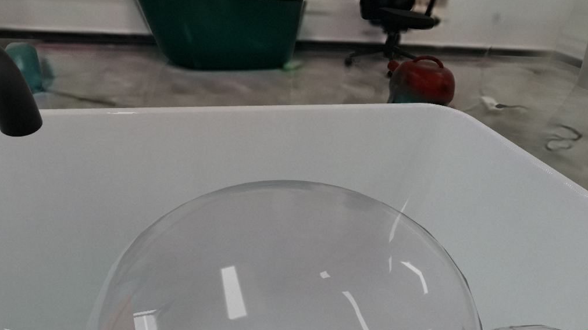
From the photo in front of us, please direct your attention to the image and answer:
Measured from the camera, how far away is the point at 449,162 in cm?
96.8

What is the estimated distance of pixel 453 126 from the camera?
0.972 metres

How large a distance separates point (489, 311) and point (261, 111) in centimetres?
62.5

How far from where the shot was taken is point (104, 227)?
0.852m

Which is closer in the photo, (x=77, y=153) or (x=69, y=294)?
(x=77, y=153)

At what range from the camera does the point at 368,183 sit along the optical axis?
102.2 cm

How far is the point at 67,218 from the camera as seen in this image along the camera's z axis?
821mm

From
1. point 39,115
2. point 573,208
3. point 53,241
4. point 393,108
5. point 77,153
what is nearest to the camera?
point 39,115

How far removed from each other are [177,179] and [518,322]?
0.740 m

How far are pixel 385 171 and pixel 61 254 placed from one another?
779mm

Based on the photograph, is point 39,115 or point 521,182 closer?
point 39,115

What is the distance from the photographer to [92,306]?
0.896m

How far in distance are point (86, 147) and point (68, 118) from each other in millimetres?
64

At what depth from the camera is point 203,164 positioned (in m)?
0.867

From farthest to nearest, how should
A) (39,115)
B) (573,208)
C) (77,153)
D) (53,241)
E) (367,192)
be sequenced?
(367,192)
(53,241)
(77,153)
(573,208)
(39,115)

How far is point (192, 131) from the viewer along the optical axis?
0.830 metres

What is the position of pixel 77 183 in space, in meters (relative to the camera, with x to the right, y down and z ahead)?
(-0.441, 0.038, 0.801)

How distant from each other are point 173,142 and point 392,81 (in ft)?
4.169

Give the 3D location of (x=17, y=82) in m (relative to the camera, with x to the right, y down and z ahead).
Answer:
(-0.153, -0.046, 0.217)

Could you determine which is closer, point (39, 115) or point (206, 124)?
point (39, 115)

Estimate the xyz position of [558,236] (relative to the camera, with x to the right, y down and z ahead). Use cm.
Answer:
(48.2, 13.1, 71.2)

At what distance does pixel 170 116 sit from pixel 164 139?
52 millimetres

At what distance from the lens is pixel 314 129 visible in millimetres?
916
